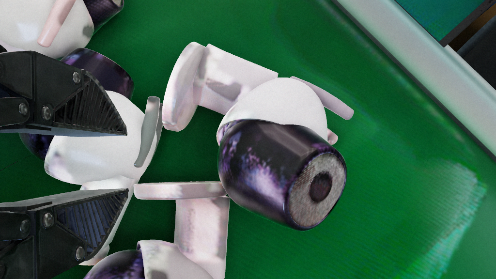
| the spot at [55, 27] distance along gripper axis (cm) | 9 |
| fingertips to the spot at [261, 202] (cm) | right 7 / down 3 / forward 7 |
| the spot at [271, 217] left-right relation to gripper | right |
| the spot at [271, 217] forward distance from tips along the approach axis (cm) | 8 |
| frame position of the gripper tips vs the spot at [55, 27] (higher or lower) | lower |
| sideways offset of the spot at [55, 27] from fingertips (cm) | left 9 |
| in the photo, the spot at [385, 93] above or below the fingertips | above |
